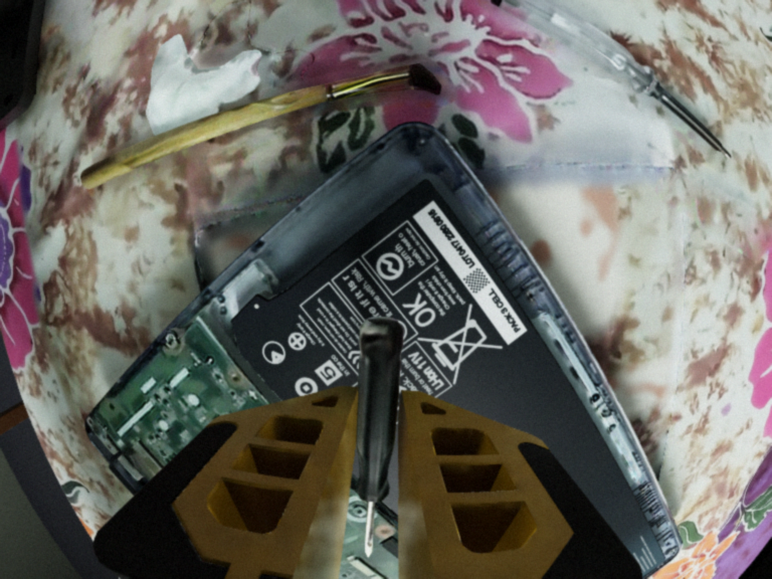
Tell me the distance between the camera and the clear screwdriver at (568,25). Tell me briefly.

The clear screwdriver at (568,25) sits about 4.5 in away.

How much should the hand move up or down, in its own frame, to line up with the wooden handled paintbrush? Tell me briefly.

Move 2.1 in up.

Please give the three-axis offset from the jaws to the crumpled white tissue. Use a full sentence.

Move 3.4 in to the left, 3.0 in up and 3.3 in forward.

Tell me how much farther the gripper must advance to line up with the wooden handled paintbrush. Tell me briefly.

Roughly 2.8 in.

what correction lines the end effector up with the clear screwdriver at (568,25)? horizontal and vertical
Tell me briefly.

Translate 2.8 in to the right and 4.2 in up.

